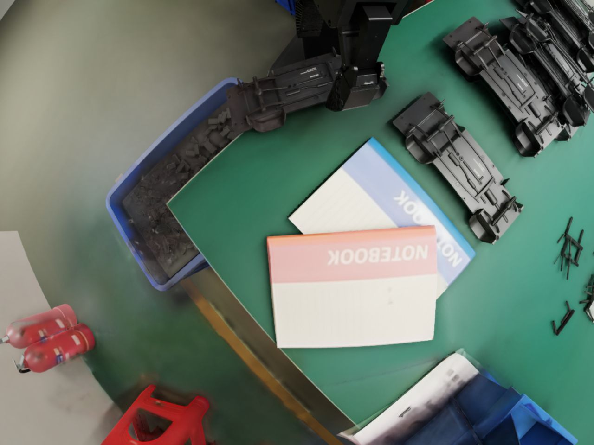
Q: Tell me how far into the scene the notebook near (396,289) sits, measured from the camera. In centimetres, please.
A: about 30.0 centimeters
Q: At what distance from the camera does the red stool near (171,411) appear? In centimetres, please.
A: about 97.6 centimeters
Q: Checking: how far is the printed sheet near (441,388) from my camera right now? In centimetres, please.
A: about 30.9 centimeters
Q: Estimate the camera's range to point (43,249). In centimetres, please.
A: about 123.3 centimeters
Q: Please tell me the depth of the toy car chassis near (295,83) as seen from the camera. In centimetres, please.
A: about 31.1 centimeters
